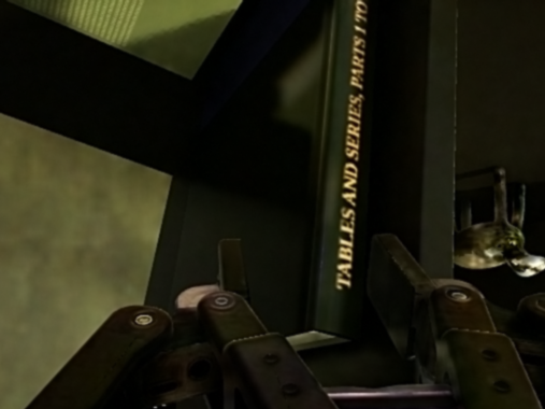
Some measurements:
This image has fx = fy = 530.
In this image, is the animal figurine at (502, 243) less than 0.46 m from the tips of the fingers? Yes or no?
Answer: Yes
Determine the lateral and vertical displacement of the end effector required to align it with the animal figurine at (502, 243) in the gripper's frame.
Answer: 0.222 m to the right and 0.109 m down
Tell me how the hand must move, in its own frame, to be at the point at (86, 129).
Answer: 0.150 m to the left, 0.039 m down and 0.385 m forward
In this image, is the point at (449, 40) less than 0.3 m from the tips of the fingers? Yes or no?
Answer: Yes
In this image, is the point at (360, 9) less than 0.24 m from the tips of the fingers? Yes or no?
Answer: Yes
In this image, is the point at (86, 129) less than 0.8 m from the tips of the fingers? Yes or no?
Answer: Yes
